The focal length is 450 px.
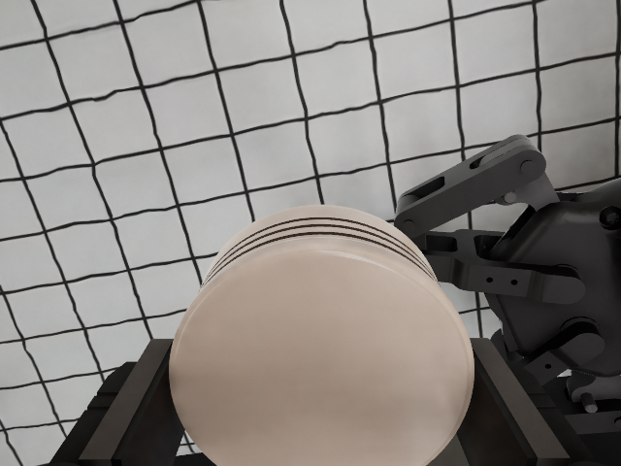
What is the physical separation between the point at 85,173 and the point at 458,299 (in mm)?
265

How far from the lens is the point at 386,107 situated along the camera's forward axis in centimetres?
28.0

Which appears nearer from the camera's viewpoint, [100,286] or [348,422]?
[348,422]

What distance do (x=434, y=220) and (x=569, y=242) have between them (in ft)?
0.163

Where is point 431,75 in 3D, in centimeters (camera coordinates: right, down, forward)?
(7.3, -9.5, 27.3)

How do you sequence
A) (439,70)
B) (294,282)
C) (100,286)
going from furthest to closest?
(100,286) > (439,70) > (294,282)

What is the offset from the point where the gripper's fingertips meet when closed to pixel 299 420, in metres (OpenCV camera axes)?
(-0.005, 0.006, -0.012)

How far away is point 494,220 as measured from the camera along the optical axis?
302mm

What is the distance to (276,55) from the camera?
27.1 cm

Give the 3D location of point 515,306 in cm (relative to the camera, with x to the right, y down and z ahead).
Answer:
(8.4, 3.0, 18.7)

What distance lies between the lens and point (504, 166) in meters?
0.164

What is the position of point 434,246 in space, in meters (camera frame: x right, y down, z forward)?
(0.055, 0.006, 0.204)

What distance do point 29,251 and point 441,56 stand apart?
300mm

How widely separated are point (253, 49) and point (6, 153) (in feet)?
0.571

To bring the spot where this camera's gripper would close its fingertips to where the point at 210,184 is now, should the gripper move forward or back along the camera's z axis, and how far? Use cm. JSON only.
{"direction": "forward", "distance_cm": 19.0}

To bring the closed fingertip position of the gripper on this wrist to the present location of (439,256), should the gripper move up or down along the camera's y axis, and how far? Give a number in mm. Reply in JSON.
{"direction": "up", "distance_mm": 24}

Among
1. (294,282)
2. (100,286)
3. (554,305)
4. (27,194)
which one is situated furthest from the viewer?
(100,286)

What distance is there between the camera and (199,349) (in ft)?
0.295

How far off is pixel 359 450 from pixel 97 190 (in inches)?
10.37

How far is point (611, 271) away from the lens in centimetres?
17.2

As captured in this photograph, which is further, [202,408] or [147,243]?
[147,243]

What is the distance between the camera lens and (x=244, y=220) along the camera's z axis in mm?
305

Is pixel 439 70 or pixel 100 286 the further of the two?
pixel 100 286

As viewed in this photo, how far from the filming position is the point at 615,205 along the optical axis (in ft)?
0.533

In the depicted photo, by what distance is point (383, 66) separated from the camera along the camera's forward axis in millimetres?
272

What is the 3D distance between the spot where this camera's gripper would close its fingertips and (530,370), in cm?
12.5

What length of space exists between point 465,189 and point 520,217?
3.4 cm
